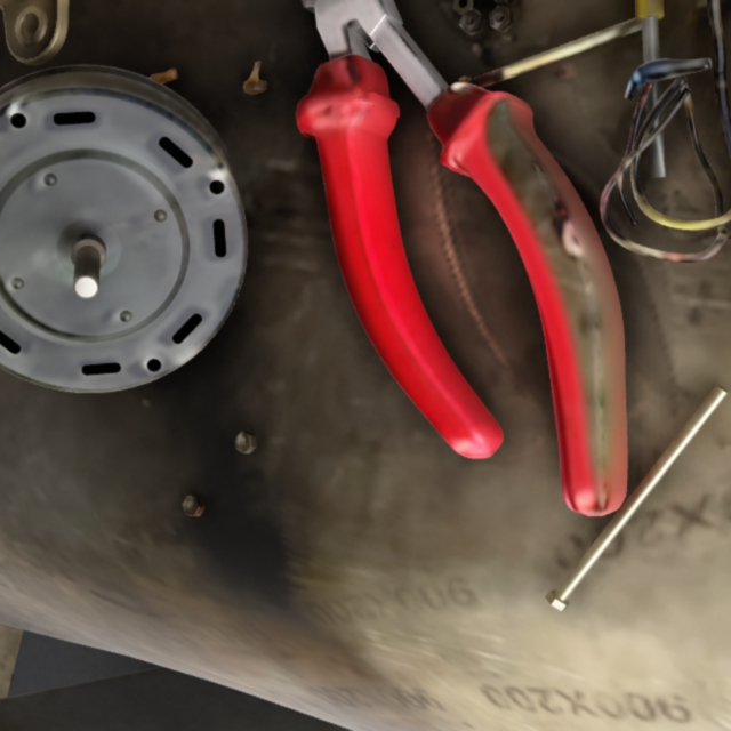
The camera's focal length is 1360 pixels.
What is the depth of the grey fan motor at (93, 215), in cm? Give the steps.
Real span ≈ 9.7 cm
Opposite edges: (37, 384), (140, 74)
Span in pixels = √((140 - 37)² + (384 - 74)²) = 327 px
Depth = focal length × real span / span in pixels = 1360 × 9.7 / 327 = 40.3 cm
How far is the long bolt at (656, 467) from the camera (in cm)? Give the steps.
Real span ≈ 7.3 cm
Opposite edges: (552, 606), (719, 385)
Span in pixels = √((719 - 552)² + (606 - 385)²) = 277 px
Depth = focal length × real span / span in pixels = 1360 × 7.3 / 277 = 35.8 cm
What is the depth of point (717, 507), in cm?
34.6
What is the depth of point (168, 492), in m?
0.44
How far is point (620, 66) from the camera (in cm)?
36.7
